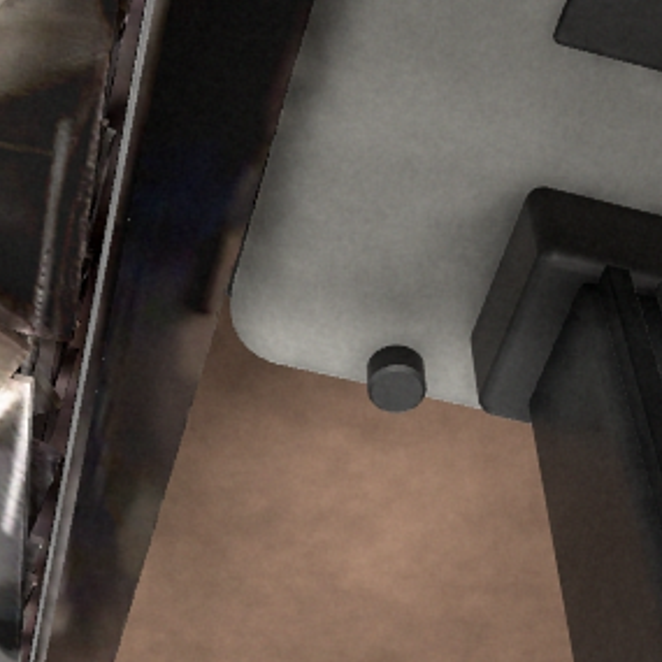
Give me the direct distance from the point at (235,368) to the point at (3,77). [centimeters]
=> 96.3 cm
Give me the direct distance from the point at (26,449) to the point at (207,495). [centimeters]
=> 100.7 cm
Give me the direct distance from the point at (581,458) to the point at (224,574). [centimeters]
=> 64.2 cm
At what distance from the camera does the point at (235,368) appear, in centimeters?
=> 131.7 cm
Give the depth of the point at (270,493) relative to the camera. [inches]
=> 54.8 in
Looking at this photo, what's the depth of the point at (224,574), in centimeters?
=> 144.6 cm
